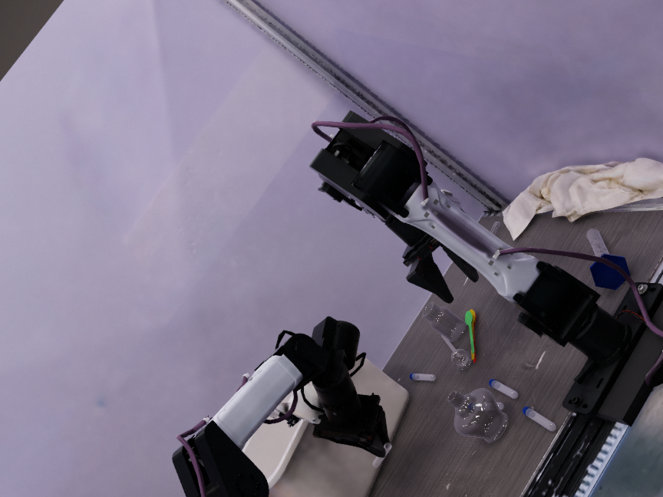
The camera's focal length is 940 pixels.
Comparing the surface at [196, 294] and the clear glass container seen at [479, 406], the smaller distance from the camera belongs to the clear glass container seen at [479, 406].
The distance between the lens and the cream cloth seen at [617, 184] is 4.9 feet.
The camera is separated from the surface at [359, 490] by 5.3 feet.
